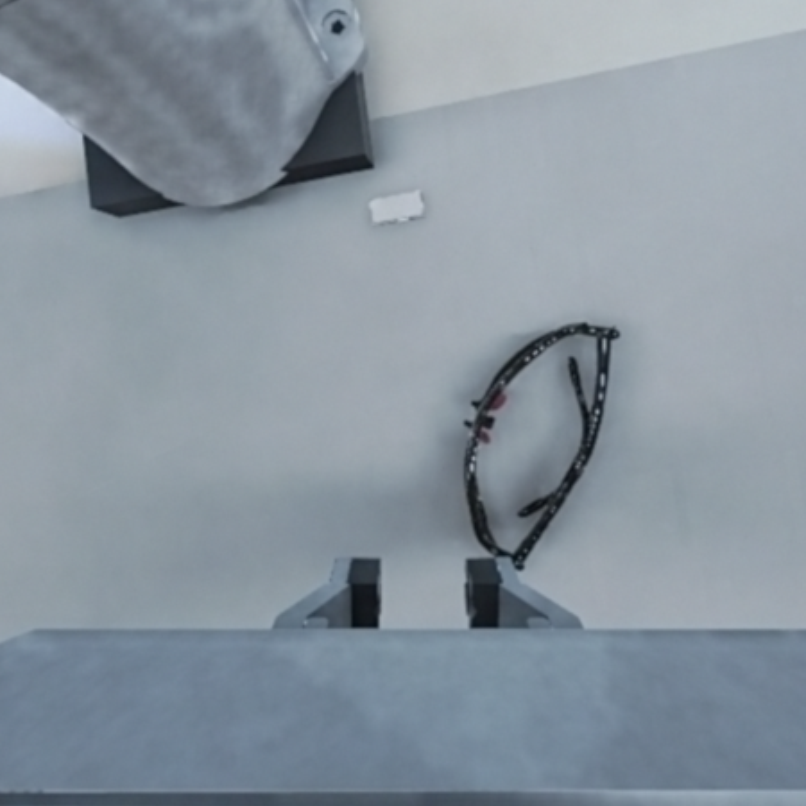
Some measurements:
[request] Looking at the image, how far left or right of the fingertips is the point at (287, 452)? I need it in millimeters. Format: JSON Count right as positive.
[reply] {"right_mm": -78}
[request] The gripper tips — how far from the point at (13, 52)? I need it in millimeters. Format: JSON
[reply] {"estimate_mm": 222}
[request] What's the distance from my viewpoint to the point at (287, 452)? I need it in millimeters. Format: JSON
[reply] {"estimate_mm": 294}
